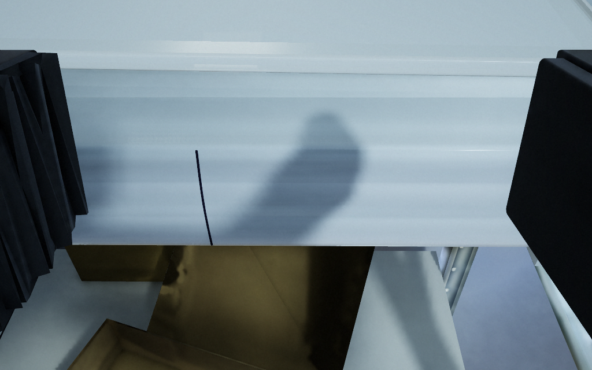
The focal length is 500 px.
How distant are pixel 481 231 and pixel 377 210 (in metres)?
0.039

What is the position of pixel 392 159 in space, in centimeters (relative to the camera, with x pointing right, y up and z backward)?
(3.0, 0.8, -15.3)

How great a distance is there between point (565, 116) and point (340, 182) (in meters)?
0.097

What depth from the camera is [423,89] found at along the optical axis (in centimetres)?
17.8

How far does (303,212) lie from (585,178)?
0.114 meters

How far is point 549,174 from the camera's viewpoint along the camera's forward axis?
71 mm

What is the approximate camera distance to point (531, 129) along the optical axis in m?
0.077

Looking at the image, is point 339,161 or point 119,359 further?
point 119,359

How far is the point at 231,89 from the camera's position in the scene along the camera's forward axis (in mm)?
179

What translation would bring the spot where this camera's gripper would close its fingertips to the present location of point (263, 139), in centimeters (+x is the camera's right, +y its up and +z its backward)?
(-1.0, 0.7, -7.4)

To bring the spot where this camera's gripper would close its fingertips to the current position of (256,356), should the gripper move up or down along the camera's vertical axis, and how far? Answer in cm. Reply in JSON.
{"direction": "down", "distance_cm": 22.5}

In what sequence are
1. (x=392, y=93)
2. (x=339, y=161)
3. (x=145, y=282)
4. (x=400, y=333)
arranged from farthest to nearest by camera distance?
(x=145, y=282) > (x=400, y=333) > (x=392, y=93) > (x=339, y=161)

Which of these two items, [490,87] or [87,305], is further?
[87,305]

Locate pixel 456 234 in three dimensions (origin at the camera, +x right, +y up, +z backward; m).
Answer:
(0.057, -0.017, -0.177)

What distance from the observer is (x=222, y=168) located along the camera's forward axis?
0.514 ft

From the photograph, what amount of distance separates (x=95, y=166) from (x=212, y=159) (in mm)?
37

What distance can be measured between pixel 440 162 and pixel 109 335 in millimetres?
671

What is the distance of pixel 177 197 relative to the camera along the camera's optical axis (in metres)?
0.166

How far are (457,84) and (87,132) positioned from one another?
0.128m

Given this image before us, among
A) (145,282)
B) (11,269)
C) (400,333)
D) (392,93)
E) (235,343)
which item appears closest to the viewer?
(11,269)

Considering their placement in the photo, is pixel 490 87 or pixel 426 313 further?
pixel 426 313

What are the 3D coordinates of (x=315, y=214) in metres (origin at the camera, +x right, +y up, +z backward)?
(0.007, -0.010, -0.171)

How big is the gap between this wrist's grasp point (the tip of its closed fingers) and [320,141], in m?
0.074

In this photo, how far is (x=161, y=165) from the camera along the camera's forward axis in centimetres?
15.6

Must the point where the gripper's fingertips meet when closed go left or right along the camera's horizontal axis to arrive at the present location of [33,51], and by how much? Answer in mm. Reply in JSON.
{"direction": "left", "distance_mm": 39}

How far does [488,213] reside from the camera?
17.0 centimetres

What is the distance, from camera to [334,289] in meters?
0.573
